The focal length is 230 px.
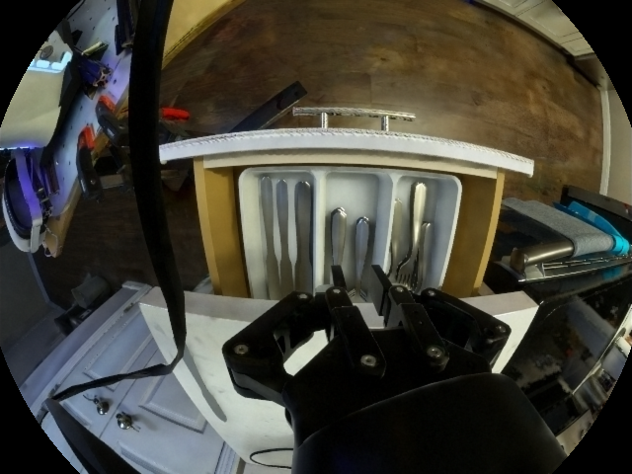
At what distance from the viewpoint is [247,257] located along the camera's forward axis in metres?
0.31

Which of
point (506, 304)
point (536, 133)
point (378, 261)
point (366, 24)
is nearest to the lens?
point (506, 304)

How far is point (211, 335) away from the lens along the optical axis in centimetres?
20.8

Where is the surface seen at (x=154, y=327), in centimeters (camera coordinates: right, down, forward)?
(-19.6, 11.0, 21.7)

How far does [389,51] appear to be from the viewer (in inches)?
31.32

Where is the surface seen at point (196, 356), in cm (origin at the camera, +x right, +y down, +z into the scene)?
(-14.5, 14.5, 22.7)

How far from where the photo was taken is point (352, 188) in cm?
31.5

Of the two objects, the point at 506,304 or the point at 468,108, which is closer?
the point at 506,304

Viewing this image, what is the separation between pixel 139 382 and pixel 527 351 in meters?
1.19

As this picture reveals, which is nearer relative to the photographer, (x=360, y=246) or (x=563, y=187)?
(x=360, y=246)

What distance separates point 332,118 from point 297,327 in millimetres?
1007

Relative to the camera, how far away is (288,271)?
1.191 ft

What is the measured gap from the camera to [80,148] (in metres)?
0.17

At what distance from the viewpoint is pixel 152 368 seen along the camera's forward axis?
0.08 metres

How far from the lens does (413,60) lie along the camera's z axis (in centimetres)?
80.0

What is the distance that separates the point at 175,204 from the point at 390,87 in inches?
49.92

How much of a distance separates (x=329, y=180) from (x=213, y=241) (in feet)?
0.57
